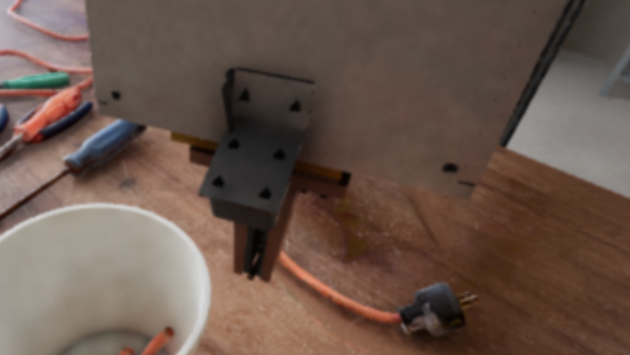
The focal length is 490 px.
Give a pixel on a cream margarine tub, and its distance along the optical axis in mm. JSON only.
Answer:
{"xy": [56, 259], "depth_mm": 285}

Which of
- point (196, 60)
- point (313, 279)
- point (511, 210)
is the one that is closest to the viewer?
point (196, 60)

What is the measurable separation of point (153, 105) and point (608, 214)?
0.521 m

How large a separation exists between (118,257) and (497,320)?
12.08 inches

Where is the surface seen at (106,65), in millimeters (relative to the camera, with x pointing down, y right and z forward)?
(-42, -79, 175)

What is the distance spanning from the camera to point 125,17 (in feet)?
0.539

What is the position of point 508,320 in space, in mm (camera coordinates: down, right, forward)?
(118, 150, 430)

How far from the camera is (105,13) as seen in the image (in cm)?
16.5

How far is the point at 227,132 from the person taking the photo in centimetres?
17.0

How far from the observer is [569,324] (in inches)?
17.30

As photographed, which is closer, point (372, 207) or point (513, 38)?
point (513, 38)

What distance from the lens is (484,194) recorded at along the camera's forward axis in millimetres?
559

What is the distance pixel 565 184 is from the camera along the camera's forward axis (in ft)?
1.950

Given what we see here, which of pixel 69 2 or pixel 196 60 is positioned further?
pixel 69 2

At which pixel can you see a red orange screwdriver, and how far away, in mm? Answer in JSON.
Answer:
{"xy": [54, 110], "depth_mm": 520}

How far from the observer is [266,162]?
0.164m

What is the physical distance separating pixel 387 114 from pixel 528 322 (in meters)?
0.332

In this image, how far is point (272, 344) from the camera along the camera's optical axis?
0.366 meters

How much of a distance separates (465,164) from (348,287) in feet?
0.892
